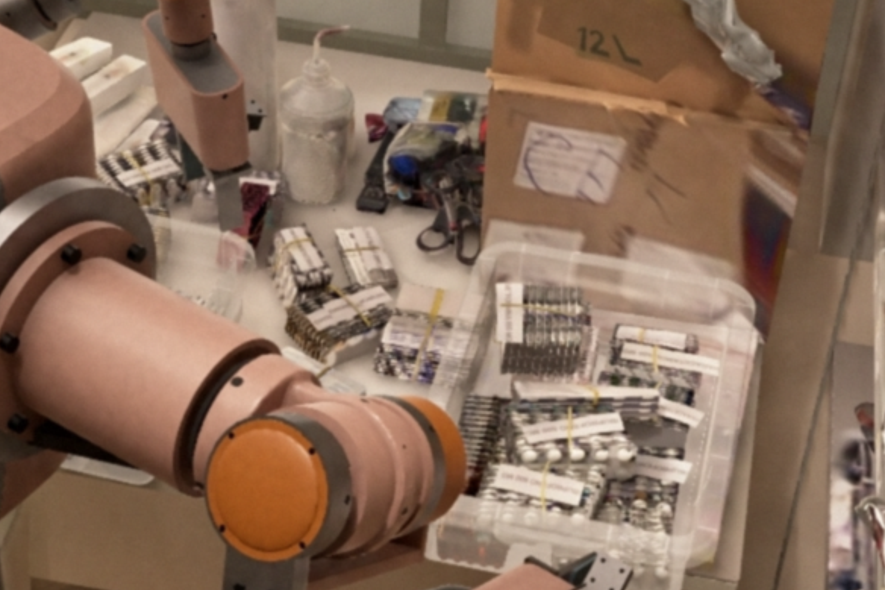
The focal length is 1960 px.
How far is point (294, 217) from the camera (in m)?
2.06
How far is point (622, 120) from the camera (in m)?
1.82
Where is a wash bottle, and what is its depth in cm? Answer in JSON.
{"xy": [325, 160], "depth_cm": 203.9}
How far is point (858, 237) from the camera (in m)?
2.09
